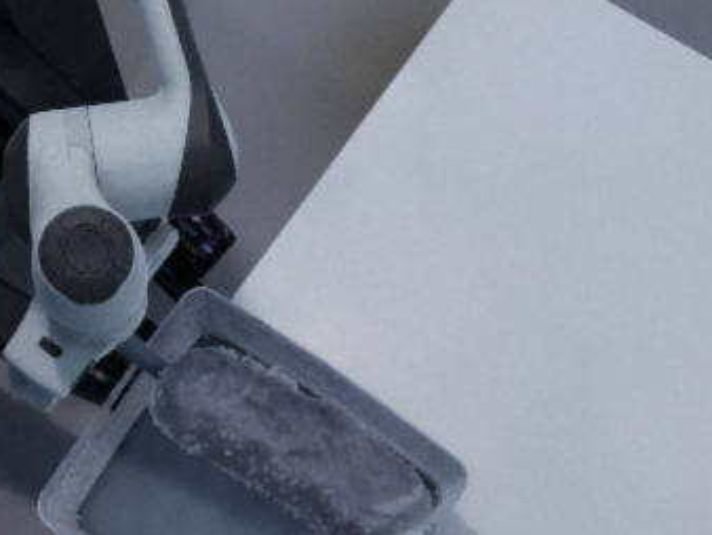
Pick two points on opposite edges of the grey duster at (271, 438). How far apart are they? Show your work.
True size ~ 10.3 cm
Edge pixels: (244, 484), (301, 391)
Size in pixels = sqrt((301 - 244)**2 + (484 - 391)**2) = 109 px
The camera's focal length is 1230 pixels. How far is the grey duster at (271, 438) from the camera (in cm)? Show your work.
Depth = focal length * true size / size in pixels = 1230 * 10.3 / 109 = 116.2 cm
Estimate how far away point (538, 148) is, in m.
1.432
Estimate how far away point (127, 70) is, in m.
2.325
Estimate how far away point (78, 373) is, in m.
1.014
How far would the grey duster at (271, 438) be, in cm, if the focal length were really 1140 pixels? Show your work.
Depth = focal length * true size / size in pixels = 1140 * 10.3 / 109 = 107.7 cm
